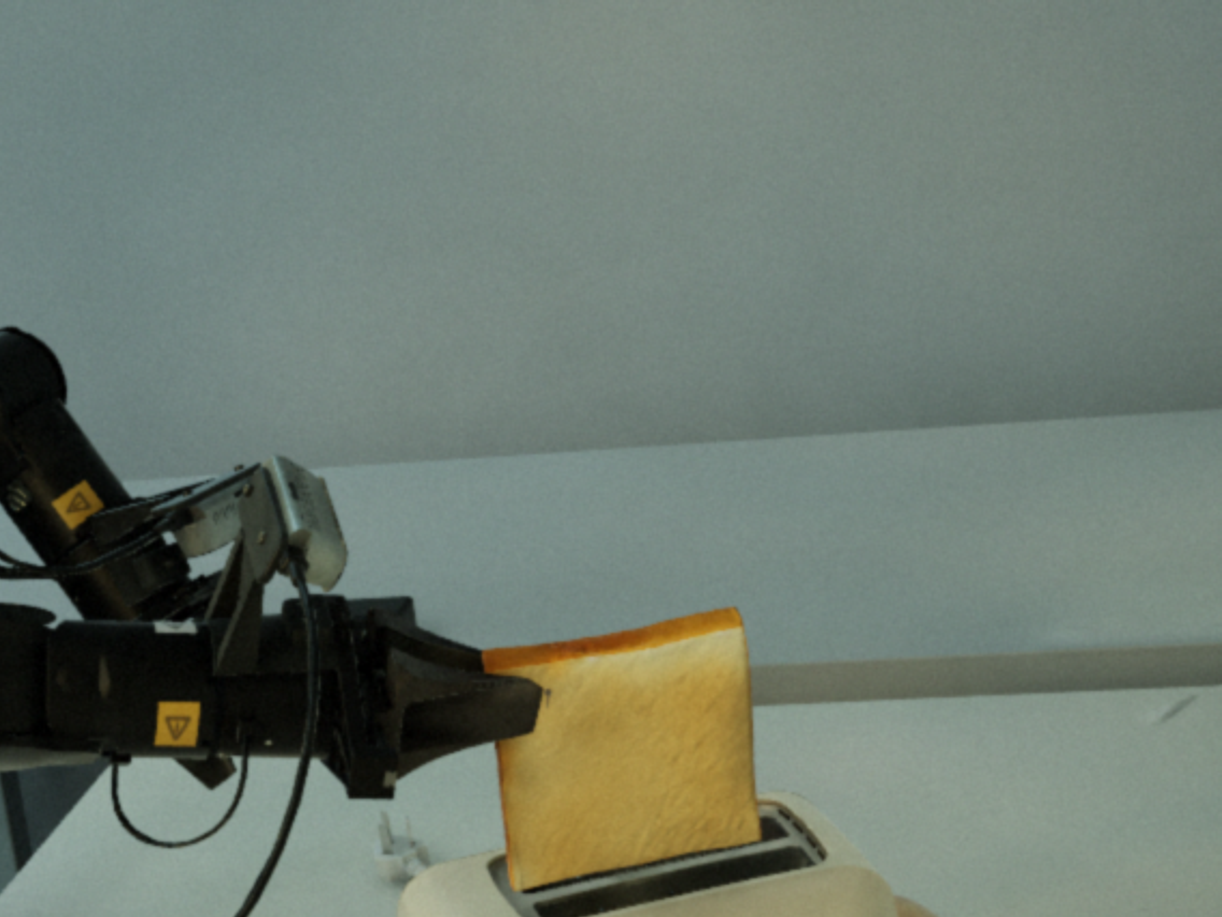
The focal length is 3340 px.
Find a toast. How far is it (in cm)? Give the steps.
Pixel: (635, 748)
Endpoints: (497, 771), (752, 726)
Span in pixels = sqrt((752 - 497)^2 + (771 - 726)^2) = 259 px
Physical span: about 11.4 cm
Distance = focal length * physical span / span in pixels = 3340 * 11.4 / 259 = 147.0 cm
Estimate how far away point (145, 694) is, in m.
1.370
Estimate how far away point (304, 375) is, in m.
2.842
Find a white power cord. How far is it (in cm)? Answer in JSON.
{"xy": [411, 851], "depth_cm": 201.2}
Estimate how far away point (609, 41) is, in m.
2.703
